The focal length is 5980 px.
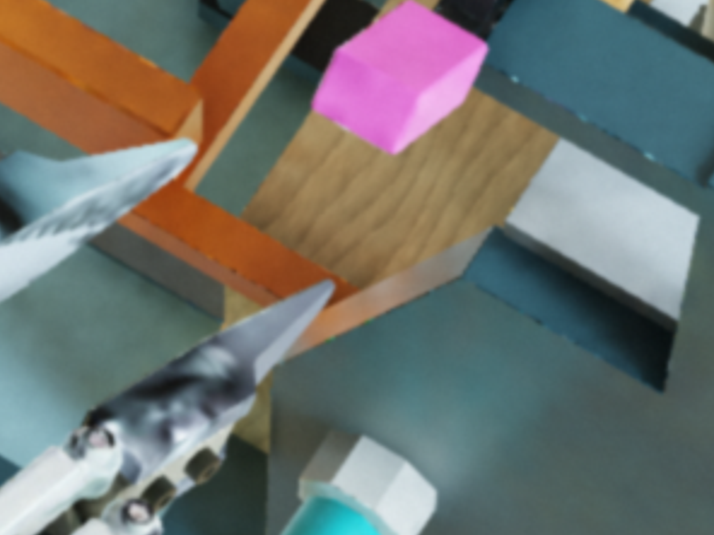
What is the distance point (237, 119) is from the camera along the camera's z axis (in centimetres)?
118.3

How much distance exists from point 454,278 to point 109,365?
247 millimetres

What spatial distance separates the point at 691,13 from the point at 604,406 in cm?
7.2

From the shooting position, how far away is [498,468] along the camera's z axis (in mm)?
1126

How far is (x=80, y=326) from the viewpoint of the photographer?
1.30 metres

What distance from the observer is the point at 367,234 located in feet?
3.90

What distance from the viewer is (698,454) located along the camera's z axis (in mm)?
1061

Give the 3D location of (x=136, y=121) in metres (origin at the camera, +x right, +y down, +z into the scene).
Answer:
(-0.043, -0.028, 1.152)

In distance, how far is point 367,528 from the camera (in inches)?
45.29

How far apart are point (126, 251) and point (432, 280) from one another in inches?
9.32

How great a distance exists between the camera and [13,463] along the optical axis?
128.4cm

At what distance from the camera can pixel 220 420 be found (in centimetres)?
91.2

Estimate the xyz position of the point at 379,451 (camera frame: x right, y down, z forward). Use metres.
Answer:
(0.004, 0.036, 1.152)

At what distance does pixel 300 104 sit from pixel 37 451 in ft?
0.33

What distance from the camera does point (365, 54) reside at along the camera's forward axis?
0.94 metres

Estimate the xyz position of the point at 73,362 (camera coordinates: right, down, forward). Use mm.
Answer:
(-61, 21, 1293)
